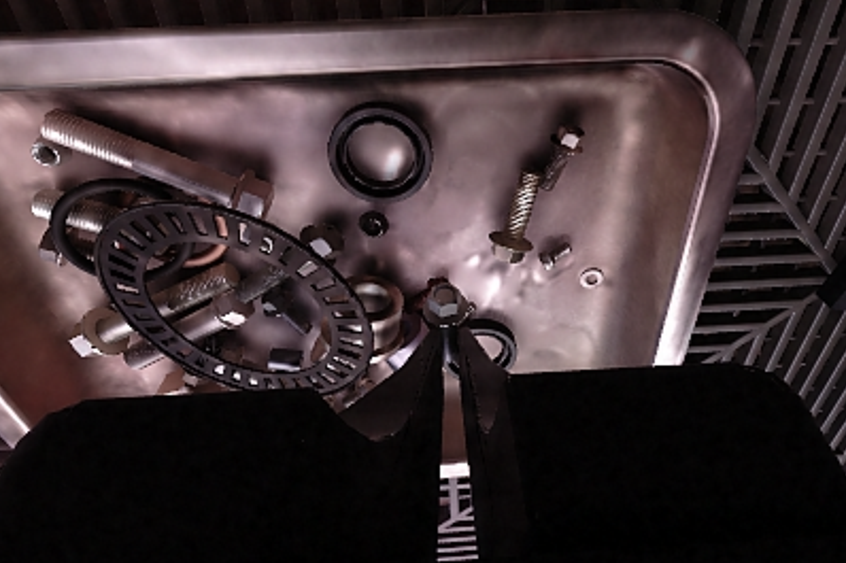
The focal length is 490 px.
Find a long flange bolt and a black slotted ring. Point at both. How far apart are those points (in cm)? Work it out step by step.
Long flange bolt: pixel (94, 328), depth: about 18.4 cm
Black slotted ring: pixel (103, 264), depth: about 16.1 cm
Offset in the image plane: about 3.2 cm
Depth offset = 18.4 - 16.1 = 2.3 cm
Distance = sqrt(offset in the image plane^2 + depth offset^2) = sqrt(3.2^2 + 2.3^2) = 3.9 cm
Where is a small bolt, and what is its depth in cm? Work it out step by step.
Position in the image: (570, 145)
Edges: (554, 186), (572, 123)
Size in pixels = sqrt((572 - 554)^2 + (186 - 123)^2) = 66 px
Real size: about 2.2 cm
Depth = focal length * real size / size in pixels = 490 * 2.2 / 66 = 16.3 cm
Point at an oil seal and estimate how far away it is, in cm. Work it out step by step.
Position in the image: (341, 143)
Edges: (343, 114), (418, 189)
Size in pixels = sqrt((418 - 343)^2 + (189 - 114)^2) = 106 px
Real size: about 3.4 cm
Depth = focal length * real size / size in pixels = 490 * 3.4 / 106 = 15.7 cm
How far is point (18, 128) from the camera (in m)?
0.15
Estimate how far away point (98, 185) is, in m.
0.15
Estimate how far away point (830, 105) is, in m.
0.17
